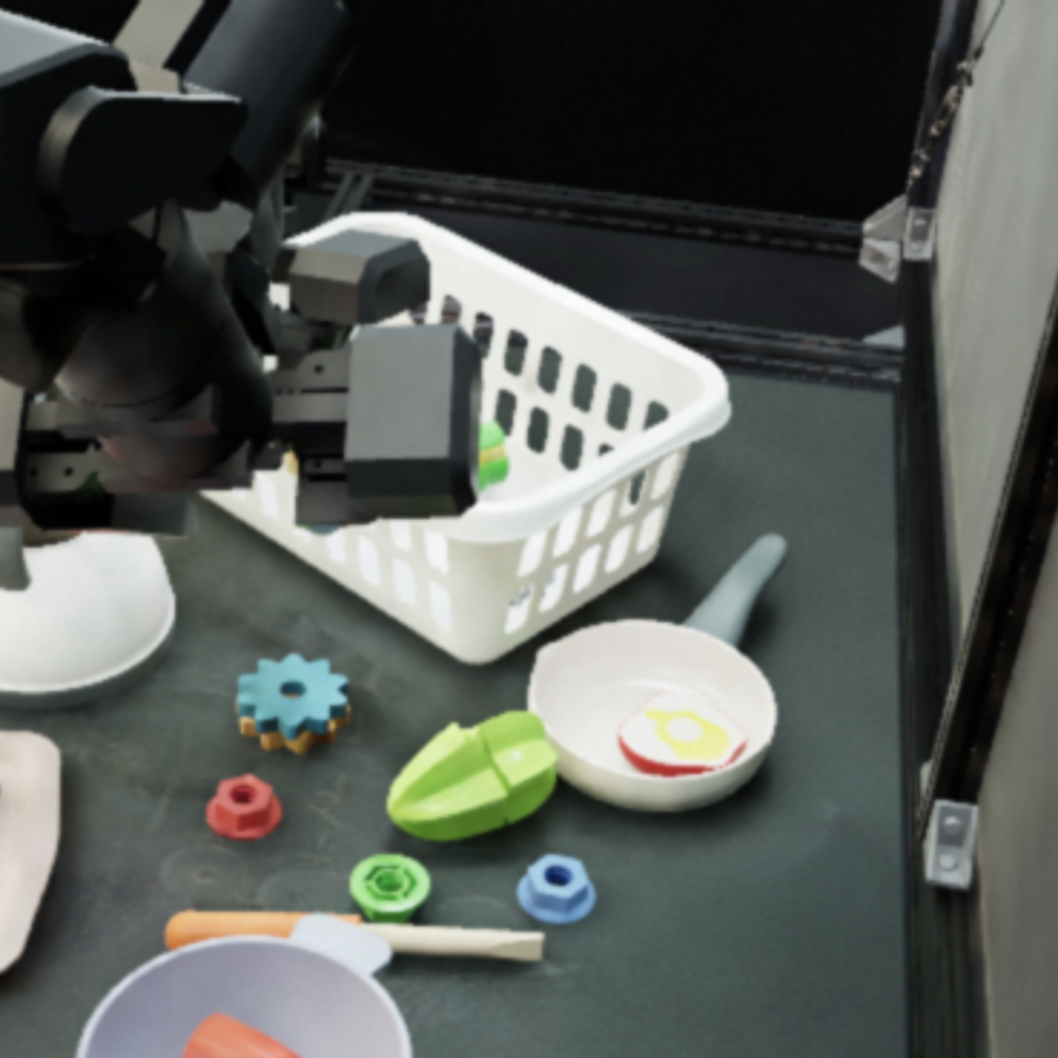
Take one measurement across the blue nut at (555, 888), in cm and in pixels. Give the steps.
Actual span ~ 3.3 cm
Opposite edges: (519, 888), (593, 888)
Span in the image = 593 - 519 = 74 px
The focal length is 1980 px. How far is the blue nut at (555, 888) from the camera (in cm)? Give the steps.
Depth = focal length * actual span / span in the image = 1980 * 3.3 / 74 = 88.3 cm
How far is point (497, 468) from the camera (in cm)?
108.1
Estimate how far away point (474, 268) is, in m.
1.096
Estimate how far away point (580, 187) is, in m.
1.406
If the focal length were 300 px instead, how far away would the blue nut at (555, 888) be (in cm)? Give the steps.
Depth = focal length * actual span / span in the image = 300 * 3.3 / 74 = 13.4 cm
